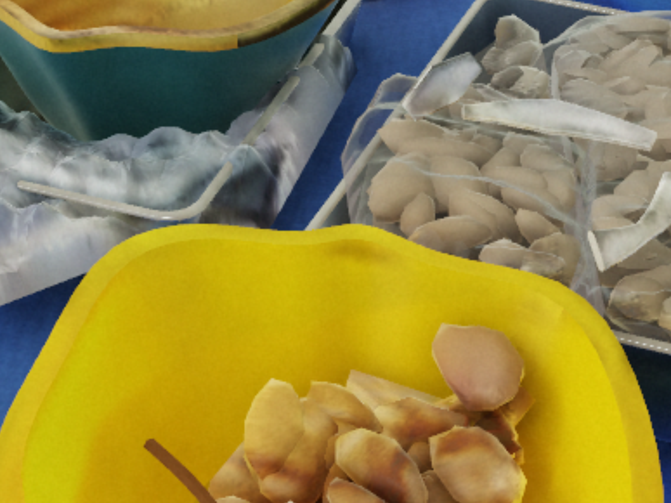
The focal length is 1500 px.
[request] What is the depth value of the spot at pixel x=195, y=502?
[reply] approx. 59.1 cm
[request] Compute the depth of the spot at pixel x=626, y=2 in camera coordinates.
[reply] approx. 92.9 cm
[request] Looking at this photo, what's the depth of the spot at pixel x=666, y=184?
[reply] approx. 59.3 cm
[request] Estimate how far the thin curved brown stick at x=184, y=479 lies from the spot at pixel x=626, y=2 in the physical scene.
[reply] approx. 52.8 cm
[request] Compute the depth of the thin curved brown stick at x=184, y=479 in camera coordinates.
[reply] approx. 51.4 cm
[request] I want to know how far the spot at pixel x=413, y=264 is from the camera.
[reply] approx. 57.6 cm
